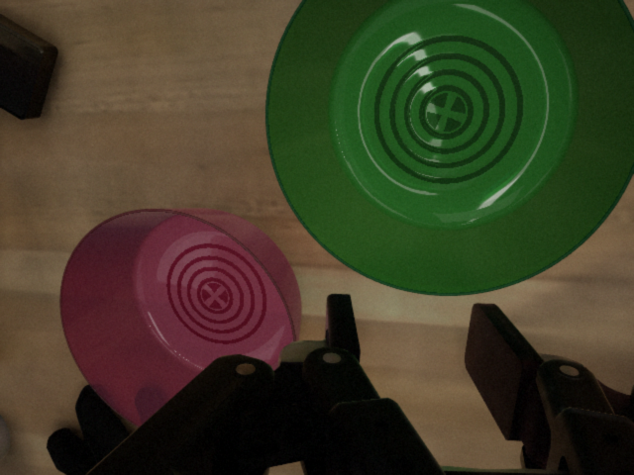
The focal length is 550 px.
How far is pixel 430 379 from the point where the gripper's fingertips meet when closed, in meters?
0.124

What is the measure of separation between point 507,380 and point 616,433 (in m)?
0.043

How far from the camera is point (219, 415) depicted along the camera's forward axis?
9.7 cm

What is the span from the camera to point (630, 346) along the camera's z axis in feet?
0.808

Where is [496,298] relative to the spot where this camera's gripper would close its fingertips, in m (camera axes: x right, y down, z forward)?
(0.057, 0.002, 0.089)

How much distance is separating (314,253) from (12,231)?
7.20 inches

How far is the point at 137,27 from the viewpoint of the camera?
0.262 m

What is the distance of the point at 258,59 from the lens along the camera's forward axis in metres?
0.251

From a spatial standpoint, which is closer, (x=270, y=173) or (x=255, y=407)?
(x=255, y=407)

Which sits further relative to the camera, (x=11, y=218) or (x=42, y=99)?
(x=11, y=218)

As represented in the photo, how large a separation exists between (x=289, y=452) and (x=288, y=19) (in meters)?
0.191

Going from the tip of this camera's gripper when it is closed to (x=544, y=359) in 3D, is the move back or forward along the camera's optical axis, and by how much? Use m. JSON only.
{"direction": "back", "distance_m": 0.032}

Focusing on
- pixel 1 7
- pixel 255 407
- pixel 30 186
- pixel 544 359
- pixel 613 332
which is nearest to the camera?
pixel 255 407

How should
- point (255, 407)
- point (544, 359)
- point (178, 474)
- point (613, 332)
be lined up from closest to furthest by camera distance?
point (178, 474) < point (255, 407) < point (544, 359) < point (613, 332)

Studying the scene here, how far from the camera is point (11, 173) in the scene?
1.006 feet

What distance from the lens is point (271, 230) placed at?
275mm

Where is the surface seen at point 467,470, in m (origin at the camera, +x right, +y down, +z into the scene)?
(0.025, 0.039, 0.092)

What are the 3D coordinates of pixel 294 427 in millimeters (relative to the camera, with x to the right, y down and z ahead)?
(-5, 40, 114)

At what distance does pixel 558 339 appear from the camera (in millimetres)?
254

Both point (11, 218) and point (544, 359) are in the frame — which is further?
point (11, 218)

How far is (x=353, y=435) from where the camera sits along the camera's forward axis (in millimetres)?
87

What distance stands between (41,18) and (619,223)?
0.289 metres

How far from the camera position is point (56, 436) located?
341 mm

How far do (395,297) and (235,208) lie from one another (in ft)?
0.302

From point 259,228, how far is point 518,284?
12.8 centimetres

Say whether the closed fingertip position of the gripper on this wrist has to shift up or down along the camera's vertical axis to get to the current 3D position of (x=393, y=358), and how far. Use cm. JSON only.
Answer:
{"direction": "down", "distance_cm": 3.5}

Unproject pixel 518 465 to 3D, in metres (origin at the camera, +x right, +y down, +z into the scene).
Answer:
(0.103, 0.117, 0.279)
